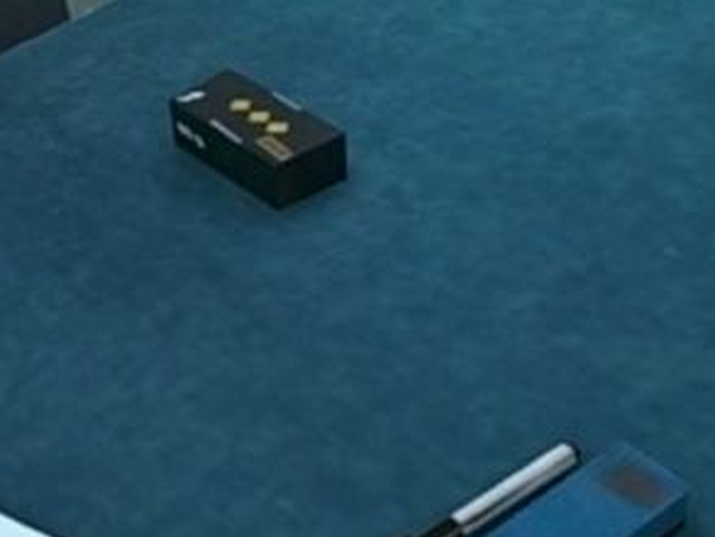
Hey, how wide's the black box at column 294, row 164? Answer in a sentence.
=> It measures about 5.9 cm.
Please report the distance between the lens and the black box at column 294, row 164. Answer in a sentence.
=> That's 89.5 cm.
